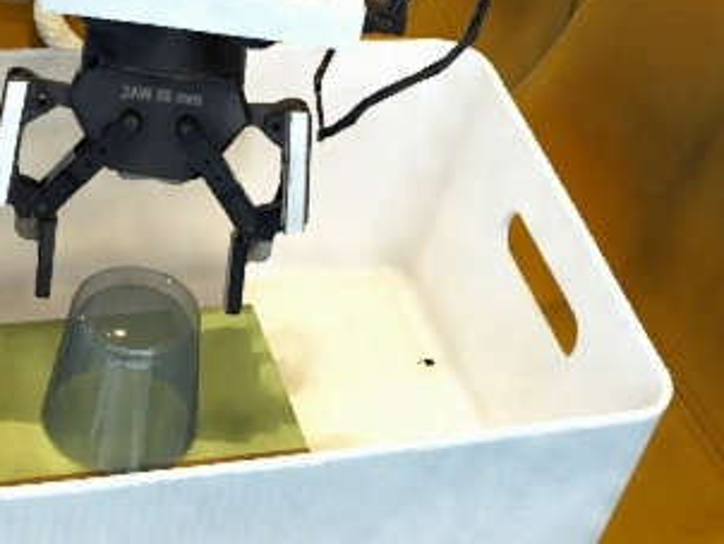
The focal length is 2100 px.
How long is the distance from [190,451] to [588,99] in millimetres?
344

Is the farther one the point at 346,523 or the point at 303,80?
the point at 303,80

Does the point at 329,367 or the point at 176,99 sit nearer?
the point at 176,99

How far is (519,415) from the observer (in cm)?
109.8

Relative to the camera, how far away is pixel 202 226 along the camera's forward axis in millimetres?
1170

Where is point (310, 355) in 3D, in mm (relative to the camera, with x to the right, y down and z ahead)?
(-29, 46, 1162)

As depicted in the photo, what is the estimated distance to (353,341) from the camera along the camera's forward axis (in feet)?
3.863

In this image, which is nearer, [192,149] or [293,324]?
[192,149]

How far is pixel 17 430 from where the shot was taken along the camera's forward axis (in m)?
1.026

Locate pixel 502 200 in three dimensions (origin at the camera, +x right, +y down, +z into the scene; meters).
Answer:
(0.075, -0.038, 1.116)

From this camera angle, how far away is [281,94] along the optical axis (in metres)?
1.127

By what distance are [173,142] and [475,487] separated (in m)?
0.211

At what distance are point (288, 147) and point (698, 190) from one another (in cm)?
28.5

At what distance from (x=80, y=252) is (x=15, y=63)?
13.4 cm

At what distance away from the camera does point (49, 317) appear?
1.144 meters

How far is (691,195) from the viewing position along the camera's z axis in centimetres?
116.3

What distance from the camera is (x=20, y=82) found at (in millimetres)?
952
